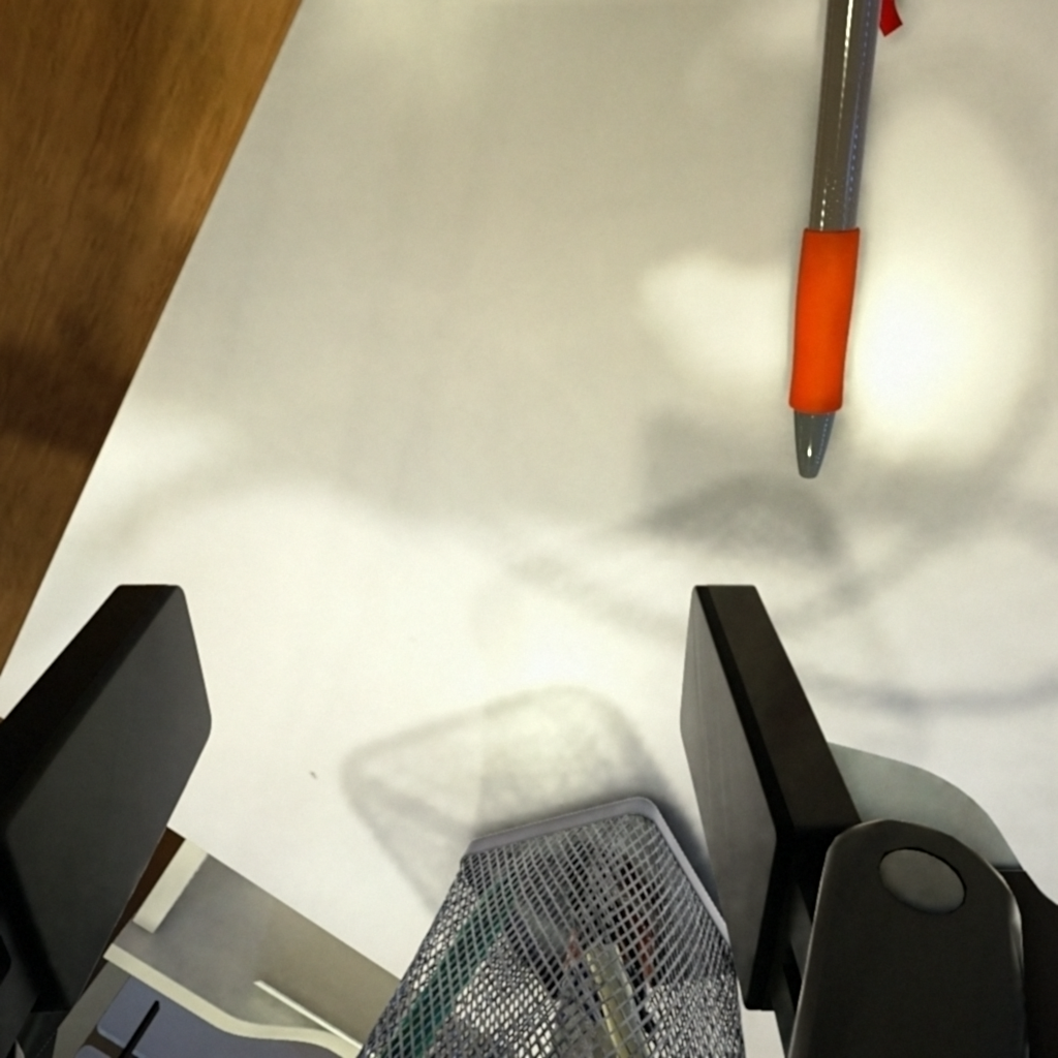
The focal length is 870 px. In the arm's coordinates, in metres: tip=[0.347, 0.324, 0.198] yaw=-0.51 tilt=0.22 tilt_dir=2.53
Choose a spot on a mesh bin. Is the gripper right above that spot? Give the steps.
Mesh bin: at (701, 951)
Where the gripper would land: (590, 369)
Error right in the image: about 0.041 m
Error up in the image: about -0.155 m
Image right, in the arm's axes = (cos(yaw), sin(yaw)) = (cos(-0.51), sin(-0.51)) = (0.873, -0.488)
Image up, in the arm's axes = (-sin(yaw), cos(yaw)) = (0.488, 0.873)
Move = error right * image right + error up * image up = 0.041 * (0.873, -0.488) + (-0.155) * (0.488, 0.873) = (-0.040, -0.155) m
Goal = tip + move = (0.347, 0.324) + (-0.040, -0.155) = (0.307, 0.169) m
Length of the move = sqrt((-0.040)^2 + (-0.155)^2) = 0.160 m
Lined up (within 0.02 m)? 0.160 >= 0.02, so no
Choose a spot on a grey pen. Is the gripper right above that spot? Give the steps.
Grey pen: at (813, 322)
Where the gripper would land: (590, 369)
Error right in the image: about 0.048 m
Error up in the image: about 0.017 m
Image right, in the arm's axes = (cos(yaw), sin(yaw)) = (cos(-0.51), sin(-0.51)) = (0.873, -0.488)
Image up, in the arm's axes = (-sin(yaw), cos(yaw)) = (0.488, 0.873)
Move = error right * image right + error up * image up = 0.048 * (0.873, -0.488) + 0.017 * (0.488, 0.873) = (0.050, -0.009) m
Goal = tip + move = (0.347, 0.324) + (0.050, -0.009) = (0.397, 0.315) m
Length of the move = sqrt(0.050^2 + (-0.009)^2) = 0.051 m
Lined up (within 0.02 m)? 0.051 >= 0.02, so no
